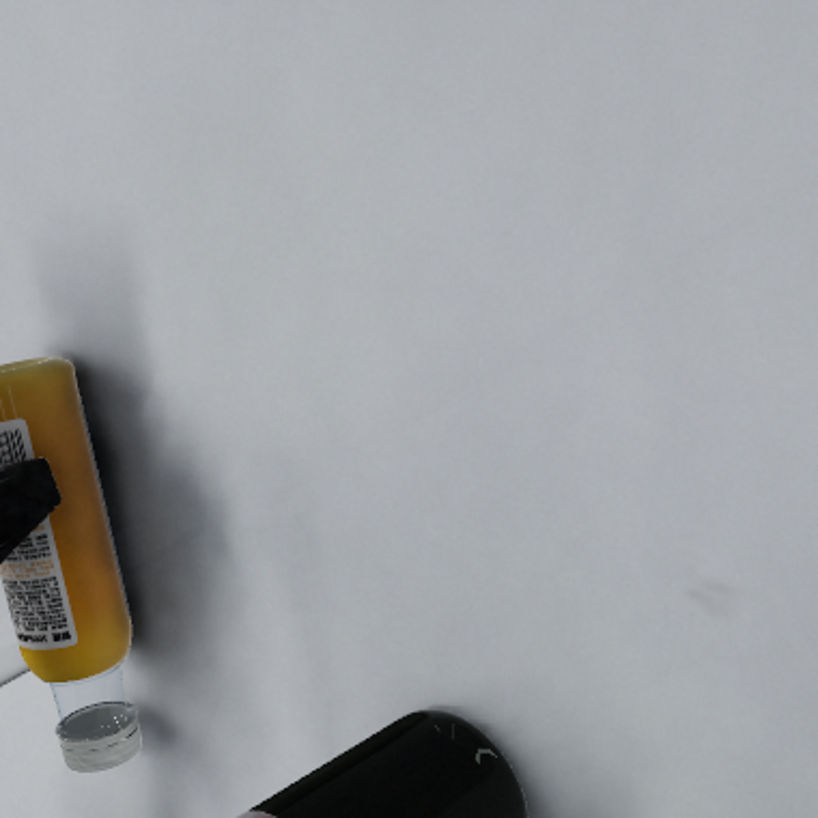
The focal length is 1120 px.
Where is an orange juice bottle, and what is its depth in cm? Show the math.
Position in the image: (59, 593)
Endpoints: (10, 364), (103, 735)
Size in pixels = √((103 - 10)² + (735 - 364)²) = 382 px
True size ≈ 17.7 cm
Depth = focal length · true size / size in pixels = 1120 · 17.7 / 382 = 51.9 cm
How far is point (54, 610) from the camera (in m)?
0.497
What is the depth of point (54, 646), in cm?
50.1
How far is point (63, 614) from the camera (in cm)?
49.7
